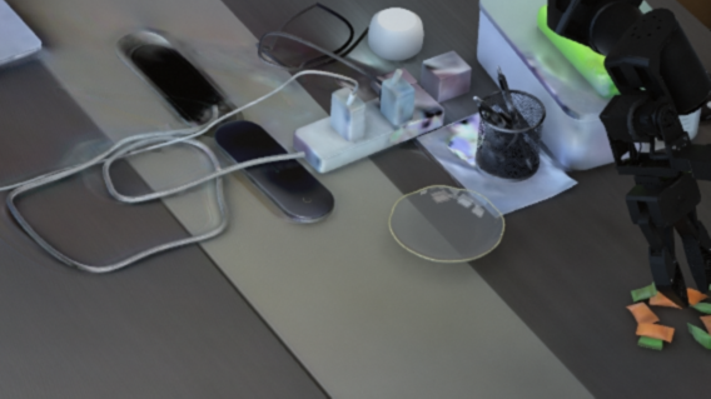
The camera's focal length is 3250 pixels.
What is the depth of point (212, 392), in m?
4.12
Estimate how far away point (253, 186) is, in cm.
443.0
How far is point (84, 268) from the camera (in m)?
4.28
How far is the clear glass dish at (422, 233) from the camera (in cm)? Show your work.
True size ≈ 15.2 cm
Opposite edges: (390, 214), (501, 235)
Size in the image = sqrt((501 - 390)^2 + (235 - 214)^2) = 113 px
Depth = focal length * true size / size in the image = 3250 * 15.2 / 113 = 437.2 cm
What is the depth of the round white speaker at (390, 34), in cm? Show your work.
True size ≈ 8.1 cm
Opposite edges: (368, 34), (424, 34)
Size in the image = 424 - 368 = 56 px
Depth = focal length * true size / size in the image = 3250 * 8.1 / 56 = 470.1 cm
